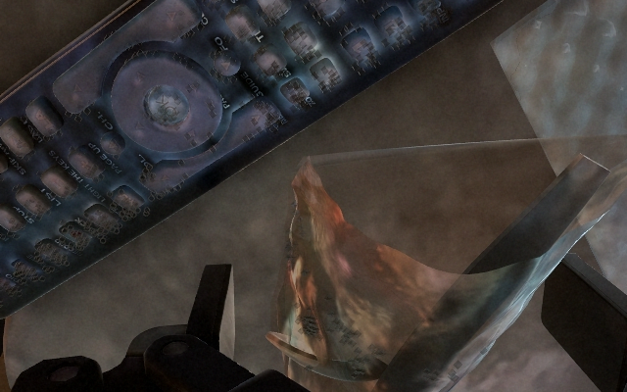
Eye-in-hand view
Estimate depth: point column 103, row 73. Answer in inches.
5 in.
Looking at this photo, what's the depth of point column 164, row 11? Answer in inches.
5 in.
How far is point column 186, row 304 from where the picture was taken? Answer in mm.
200 mm.
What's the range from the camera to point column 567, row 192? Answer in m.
0.12 m.
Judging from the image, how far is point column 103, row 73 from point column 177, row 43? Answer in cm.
2 cm.
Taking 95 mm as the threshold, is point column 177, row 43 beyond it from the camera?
Yes.
